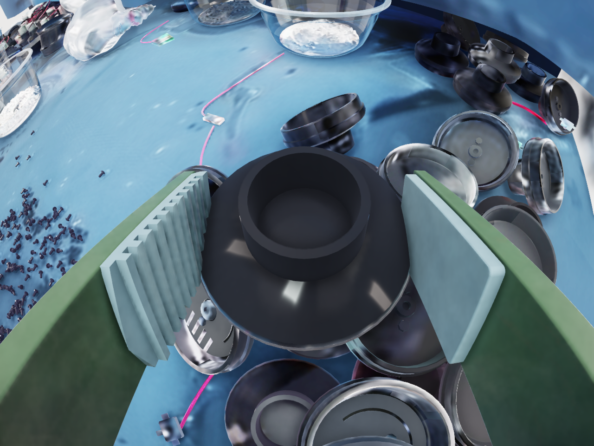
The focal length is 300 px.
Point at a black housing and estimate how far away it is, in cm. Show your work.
Location: (304, 221)
Endpoints: (204, 245), (408, 252)
Size in the image = sqrt((408 - 204)^2 + (252 - 245)^2) = 204 px
True size: about 5.4 cm
Distance = focal length * true size / size in the image = 300 * 5.4 / 204 = 7.9 cm
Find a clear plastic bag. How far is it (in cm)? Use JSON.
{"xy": [96, 22], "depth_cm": 26.9}
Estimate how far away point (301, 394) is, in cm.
11.5
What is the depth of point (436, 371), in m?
0.12
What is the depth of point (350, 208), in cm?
7.6
